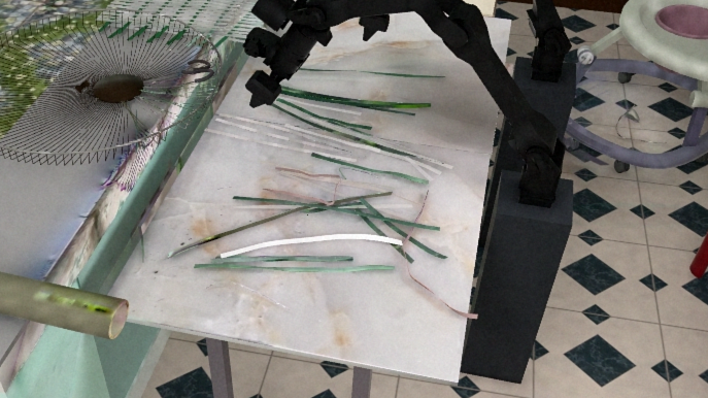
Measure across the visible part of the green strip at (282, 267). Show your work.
Actual size ≈ 35.0 cm
Endpoints: (193, 267), (394, 268)
Size in pixels = √((394 - 193)² + (268 - 267)²) = 201 px
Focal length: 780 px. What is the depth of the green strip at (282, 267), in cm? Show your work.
Distance from the camera = focal length × actual size / size in pixels = 780 × 35.0 / 201 = 135.8 cm
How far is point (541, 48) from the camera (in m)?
1.769
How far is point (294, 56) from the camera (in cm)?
146.2
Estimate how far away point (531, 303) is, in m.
1.618
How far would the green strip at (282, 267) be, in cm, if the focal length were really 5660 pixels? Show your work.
Distance from the camera = focal length × actual size / size in pixels = 5660 × 35.0 / 201 = 985.6 cm
